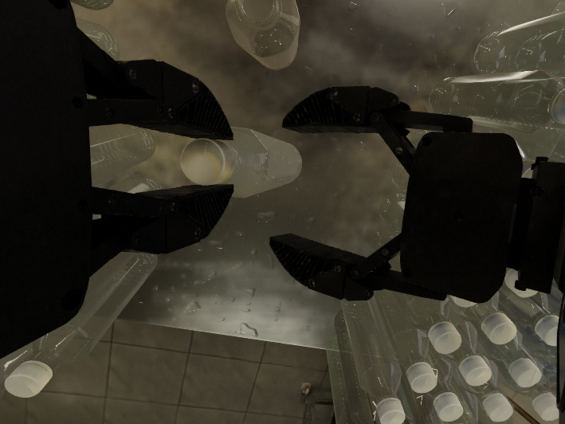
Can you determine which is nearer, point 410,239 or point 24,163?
point 24,163

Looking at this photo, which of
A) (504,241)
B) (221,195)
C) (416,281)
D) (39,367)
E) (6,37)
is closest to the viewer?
(6,37)

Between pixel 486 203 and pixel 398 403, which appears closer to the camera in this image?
pixel 486 203

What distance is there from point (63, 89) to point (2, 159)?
2.0cm

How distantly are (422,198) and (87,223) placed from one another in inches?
5.28

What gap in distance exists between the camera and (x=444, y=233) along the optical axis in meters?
0.132

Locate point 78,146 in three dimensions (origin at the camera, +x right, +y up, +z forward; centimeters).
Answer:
(-4.8, 1.7, 7.6)

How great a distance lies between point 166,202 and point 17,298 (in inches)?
2.68

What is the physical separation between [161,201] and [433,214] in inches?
4.96

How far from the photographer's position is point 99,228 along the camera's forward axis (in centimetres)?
11.6

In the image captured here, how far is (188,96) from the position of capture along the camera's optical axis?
0.141 metres

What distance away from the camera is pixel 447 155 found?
0.420 ft

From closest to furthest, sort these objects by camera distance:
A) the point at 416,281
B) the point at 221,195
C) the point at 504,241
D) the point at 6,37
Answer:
the point at 6,37 → the point at 504,241 → the point at 416,281 → the point at 221,195

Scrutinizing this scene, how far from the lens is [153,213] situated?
124 millimetres

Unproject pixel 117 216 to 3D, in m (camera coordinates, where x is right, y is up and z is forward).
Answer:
(-0.065, 0.000, 0.128)

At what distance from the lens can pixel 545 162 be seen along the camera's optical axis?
103mm

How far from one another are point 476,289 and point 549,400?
0.366 metres

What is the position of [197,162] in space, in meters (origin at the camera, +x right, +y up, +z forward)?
(-0.049, 0.032, 0.184)

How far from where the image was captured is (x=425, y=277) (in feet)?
0.459

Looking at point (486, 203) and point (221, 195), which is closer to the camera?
point (486, 203)

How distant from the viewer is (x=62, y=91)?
0.071m

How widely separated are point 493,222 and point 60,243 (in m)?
0.152

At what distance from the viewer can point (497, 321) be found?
27.6cm
